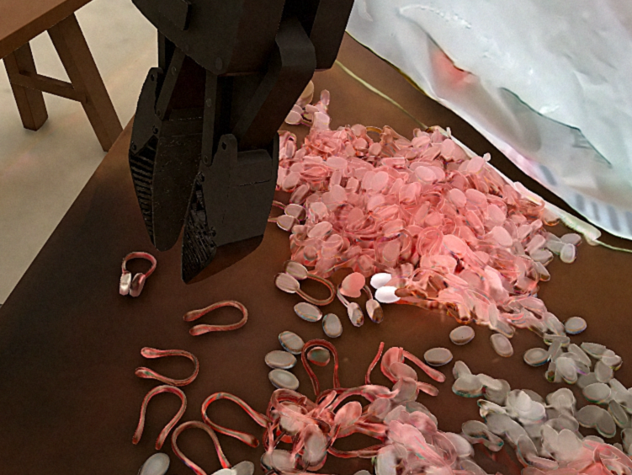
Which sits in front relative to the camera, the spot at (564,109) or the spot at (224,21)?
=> I'd say the spot at (224,21).
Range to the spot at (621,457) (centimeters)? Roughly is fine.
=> Depth: 35 cm.
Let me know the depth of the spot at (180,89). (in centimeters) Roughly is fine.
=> 30 cm.
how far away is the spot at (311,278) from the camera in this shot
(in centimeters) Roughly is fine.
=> About 44 cm from the camera.
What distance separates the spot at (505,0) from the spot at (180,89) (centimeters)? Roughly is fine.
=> Looks like 35 cm.
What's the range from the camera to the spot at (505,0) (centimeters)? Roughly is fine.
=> About 55 cm from the camera.
